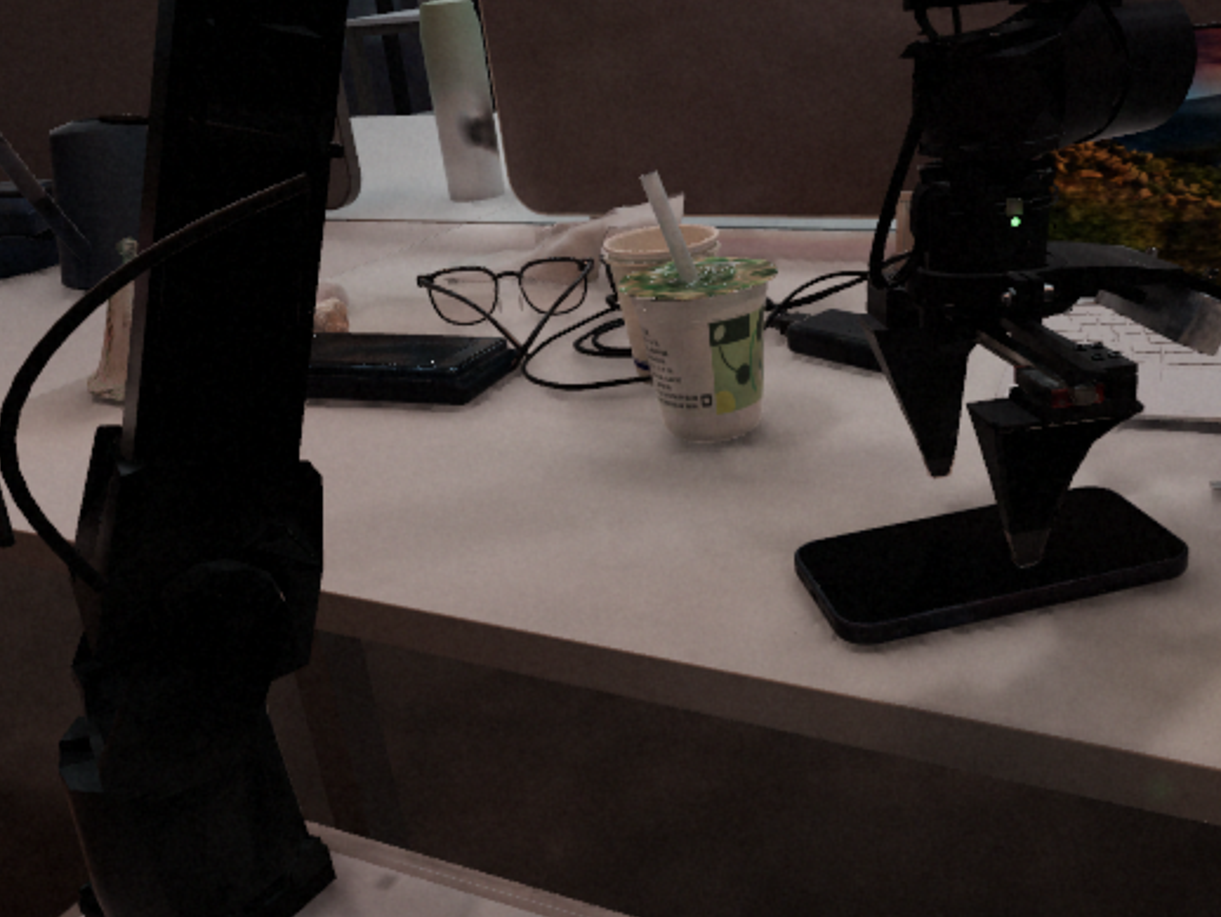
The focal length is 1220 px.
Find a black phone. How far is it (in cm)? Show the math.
Pixel: (894, 602)
Edges: (812, 598), (1165, 528)
Apparent size = √((1165 − 812)² + (598 − 528)²) = 360 px
Actual size ≈ 16.8 cm
Distance = focal length × actual size / apparent size = 1220 × 16.8 / 360 = 56.9 cm
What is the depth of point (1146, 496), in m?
0.609
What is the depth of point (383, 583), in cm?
60.0
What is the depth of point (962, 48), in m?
0.446
